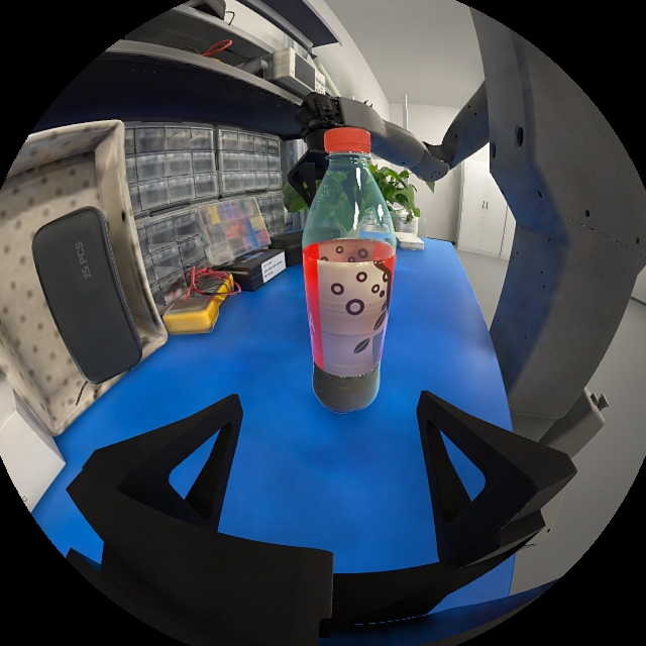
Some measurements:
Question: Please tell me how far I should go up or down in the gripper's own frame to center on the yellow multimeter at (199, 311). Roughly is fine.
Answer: In the gripper's own frame, the vertical correction needed to align with the yellow multimeter at (199, 311) is 3 centimetres down.

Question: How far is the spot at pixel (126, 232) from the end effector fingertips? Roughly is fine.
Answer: Approximately 33 centimetres.

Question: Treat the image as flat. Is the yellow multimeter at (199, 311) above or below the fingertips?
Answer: The yellow multimeter at (199, 311) appears above the fingertips in the image.

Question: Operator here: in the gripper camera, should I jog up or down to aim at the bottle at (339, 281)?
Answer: Up.

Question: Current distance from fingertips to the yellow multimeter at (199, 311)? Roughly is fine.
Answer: Approximately 28 centimetres.

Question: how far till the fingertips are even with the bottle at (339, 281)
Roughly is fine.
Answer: Approximately 5 centimetres.

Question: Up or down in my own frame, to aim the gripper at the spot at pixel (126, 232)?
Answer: In the tool frame, the vertical direction toward the spot at pixel (126, 232) is up.

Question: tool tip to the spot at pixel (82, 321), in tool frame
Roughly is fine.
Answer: Left by 29 centimetres, up by 1 centimetre and forward by 7 centimetres.

